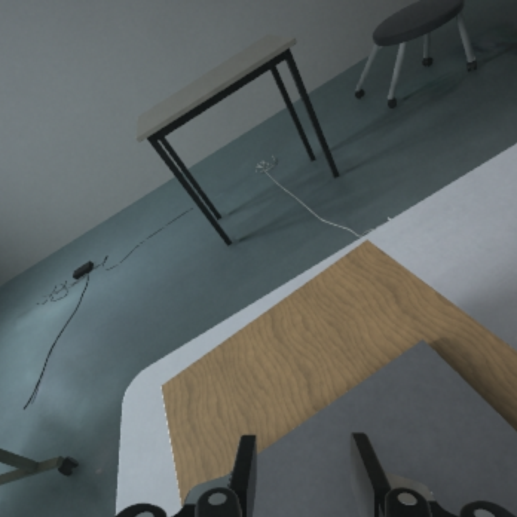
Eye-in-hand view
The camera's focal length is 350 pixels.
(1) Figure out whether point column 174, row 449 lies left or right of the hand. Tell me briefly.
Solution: Left, judging by the image.
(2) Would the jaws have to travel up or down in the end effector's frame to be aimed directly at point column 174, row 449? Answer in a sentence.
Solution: Shift down.
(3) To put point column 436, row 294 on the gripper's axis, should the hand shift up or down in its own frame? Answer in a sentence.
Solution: It's up.
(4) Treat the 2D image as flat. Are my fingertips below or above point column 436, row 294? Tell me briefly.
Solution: The fingertips appear below point column 436, row 294 in the 2D image.
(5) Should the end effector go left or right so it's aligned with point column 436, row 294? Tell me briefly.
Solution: Looks like right.
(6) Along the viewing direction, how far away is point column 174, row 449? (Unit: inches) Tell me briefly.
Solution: About 9.1 inches.
